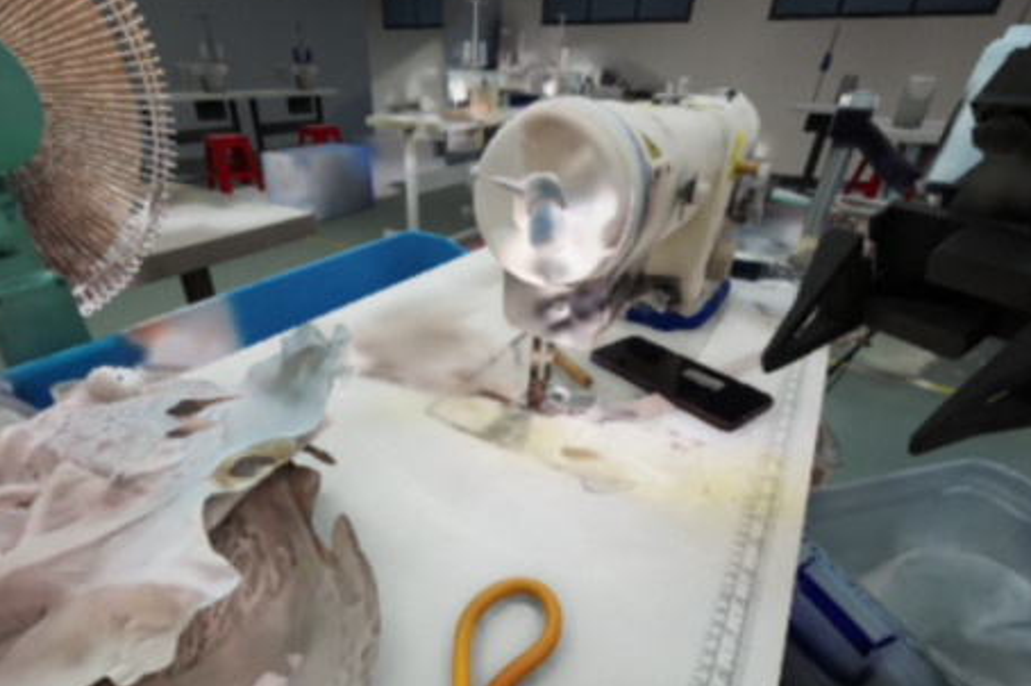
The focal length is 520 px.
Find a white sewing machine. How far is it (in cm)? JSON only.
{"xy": [577, 180], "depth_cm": 31.2}
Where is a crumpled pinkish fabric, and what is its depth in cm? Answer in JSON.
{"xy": [42, 587], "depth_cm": 21.8}
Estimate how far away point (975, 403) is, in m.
0.214
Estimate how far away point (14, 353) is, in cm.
54.9
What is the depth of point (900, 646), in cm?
74.0
